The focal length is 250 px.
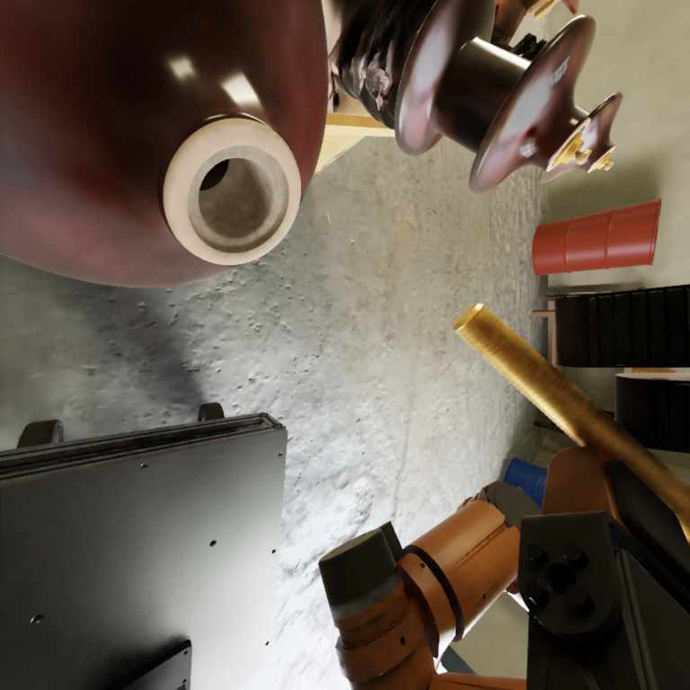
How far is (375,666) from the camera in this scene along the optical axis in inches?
8.14

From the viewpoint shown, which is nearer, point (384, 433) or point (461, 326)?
point (461, 326)

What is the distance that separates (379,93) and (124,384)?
0.881 meters

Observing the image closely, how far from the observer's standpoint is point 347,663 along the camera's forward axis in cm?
21.7

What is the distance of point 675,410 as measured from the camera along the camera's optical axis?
78mm

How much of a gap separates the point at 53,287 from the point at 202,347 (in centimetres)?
35.4

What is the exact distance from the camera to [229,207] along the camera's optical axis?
90 millimetres

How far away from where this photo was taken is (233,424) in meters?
0.608

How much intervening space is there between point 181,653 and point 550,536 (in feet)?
2.540

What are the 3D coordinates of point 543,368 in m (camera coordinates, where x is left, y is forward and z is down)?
(-0.063, 0.080, 0.008)

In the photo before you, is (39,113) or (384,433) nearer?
(39,113)

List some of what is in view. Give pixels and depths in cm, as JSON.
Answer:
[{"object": "brown insulator", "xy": [470, 101], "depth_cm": 24.3}]

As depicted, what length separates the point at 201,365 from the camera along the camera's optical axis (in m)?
0.829

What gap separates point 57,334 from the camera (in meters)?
0.623

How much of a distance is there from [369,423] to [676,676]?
139.5cm

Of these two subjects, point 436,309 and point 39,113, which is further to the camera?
point 436,309

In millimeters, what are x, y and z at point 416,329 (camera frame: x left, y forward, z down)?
(-447, 1577, -98)

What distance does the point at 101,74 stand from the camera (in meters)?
0.053
